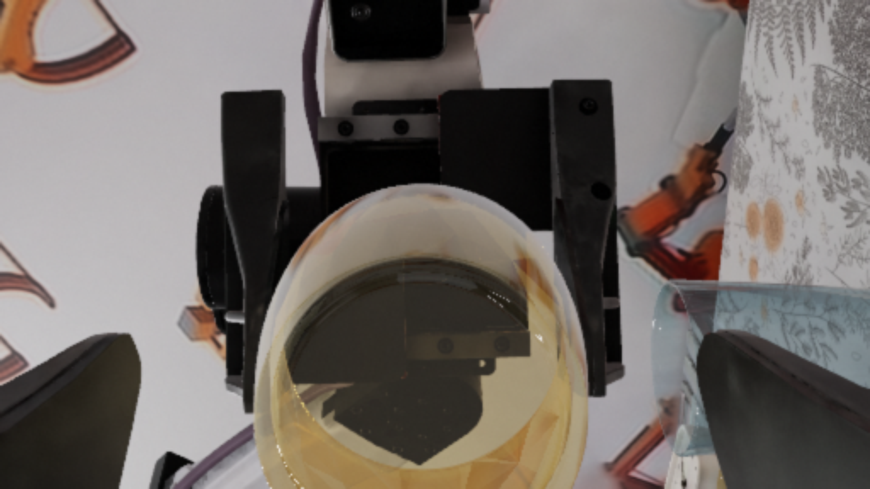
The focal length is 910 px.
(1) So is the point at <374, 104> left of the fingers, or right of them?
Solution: Left.
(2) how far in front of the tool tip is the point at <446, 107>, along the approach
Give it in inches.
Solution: 6.2 in.
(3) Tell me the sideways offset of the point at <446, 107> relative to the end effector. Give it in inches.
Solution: Right by 0.4 in.
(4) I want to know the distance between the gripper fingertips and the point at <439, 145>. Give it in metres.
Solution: 0.186 m.
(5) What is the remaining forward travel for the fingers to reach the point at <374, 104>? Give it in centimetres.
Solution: 16.8 cm.
